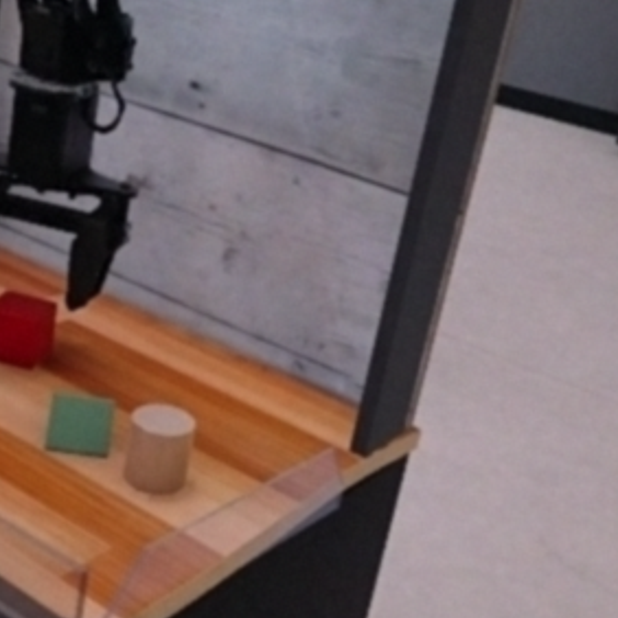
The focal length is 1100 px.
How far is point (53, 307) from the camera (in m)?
0.579
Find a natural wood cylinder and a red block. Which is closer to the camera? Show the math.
Natural wood cylinder: pixel (154, 430), depth: about 46.8 cm
Red block: pixel (18, 329), depth: about 56.2 cm
Depths: 46.8 < 56.2
Answer: natural wood cylinder
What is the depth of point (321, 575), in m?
0.540
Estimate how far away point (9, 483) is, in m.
0.467
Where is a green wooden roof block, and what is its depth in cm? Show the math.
Pixel: (77, 417)
Opposite edges: (48, 421), (111, 429)
Apparent size = sqrt((111 - 48)^2 + (429 - 421)^2) = 64 px
Real size: about 2.9 cm
Depth = focal length * real size / apparent size = 1100 * 2.9 / 64 = 49.8 cm
